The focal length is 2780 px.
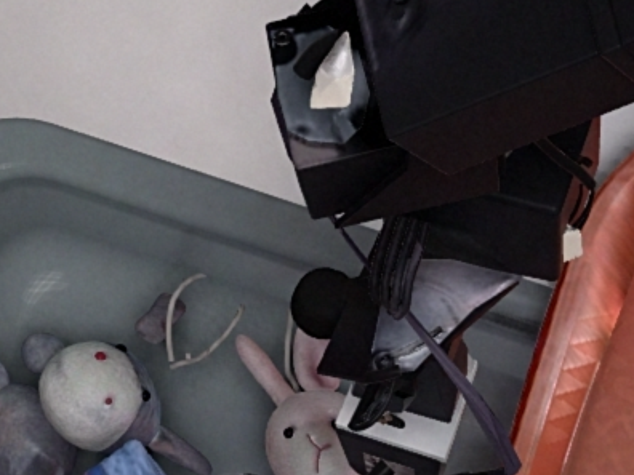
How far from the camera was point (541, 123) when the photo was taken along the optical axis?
57.1 cm

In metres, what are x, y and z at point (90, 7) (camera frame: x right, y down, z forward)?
(-0.071, -0.072, 0.871)

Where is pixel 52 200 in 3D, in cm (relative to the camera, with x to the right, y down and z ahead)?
(-8.3, -1.2, 87.7)

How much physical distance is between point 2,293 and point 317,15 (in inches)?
12.52

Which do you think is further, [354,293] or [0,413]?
[0,413]

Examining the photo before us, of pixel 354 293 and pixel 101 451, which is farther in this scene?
pixel 101 451

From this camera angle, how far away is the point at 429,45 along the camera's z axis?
1.843ft

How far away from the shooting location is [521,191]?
63.1 cm

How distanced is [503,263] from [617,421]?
0.563 feet

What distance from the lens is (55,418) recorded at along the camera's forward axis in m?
0.87

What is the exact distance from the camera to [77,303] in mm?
910

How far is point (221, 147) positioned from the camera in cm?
85.7

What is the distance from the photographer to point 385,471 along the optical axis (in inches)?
27.59

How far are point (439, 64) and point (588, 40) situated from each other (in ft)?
0.11

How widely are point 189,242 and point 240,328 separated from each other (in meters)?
0.05

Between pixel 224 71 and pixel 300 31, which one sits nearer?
pixel 300 31

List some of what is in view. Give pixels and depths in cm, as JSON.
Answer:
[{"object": "gray plush animal", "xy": [12, 461], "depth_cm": 87.3}]

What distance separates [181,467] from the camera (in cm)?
89.4
